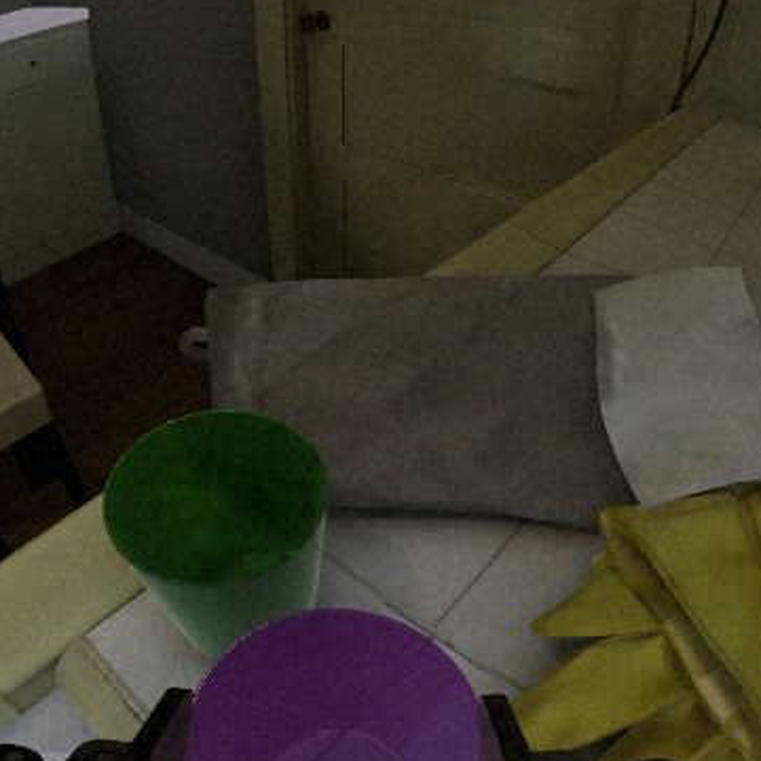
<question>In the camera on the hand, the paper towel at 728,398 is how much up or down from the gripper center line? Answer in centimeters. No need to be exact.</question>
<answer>Up by 8 cm.</answer>
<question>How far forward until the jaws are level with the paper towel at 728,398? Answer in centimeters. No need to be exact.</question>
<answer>13 cm.</answer>
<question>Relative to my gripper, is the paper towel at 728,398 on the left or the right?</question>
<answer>Right.</answer>
